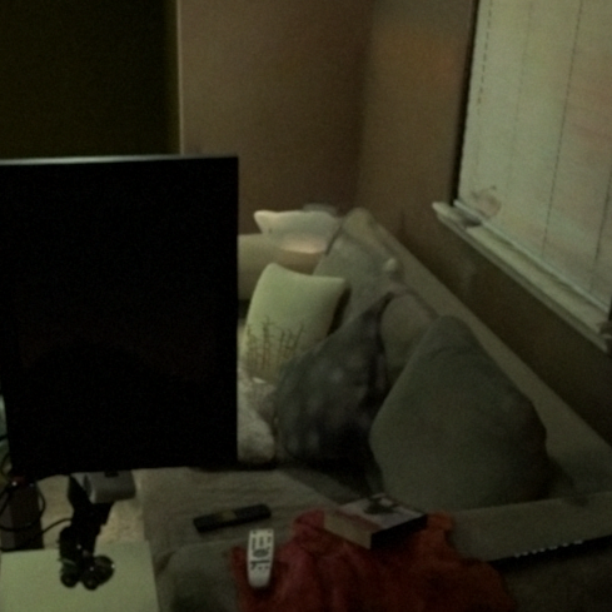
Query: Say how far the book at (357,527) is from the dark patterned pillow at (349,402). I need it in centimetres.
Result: Around 86 centimetres, point to point.
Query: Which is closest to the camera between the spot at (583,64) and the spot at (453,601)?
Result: The spot at (453,601) is closest.
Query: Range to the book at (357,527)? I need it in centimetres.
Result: It's roughly 160 centimetres from the lens.
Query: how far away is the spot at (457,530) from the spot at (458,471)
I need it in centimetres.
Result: roughly 26 centimetres
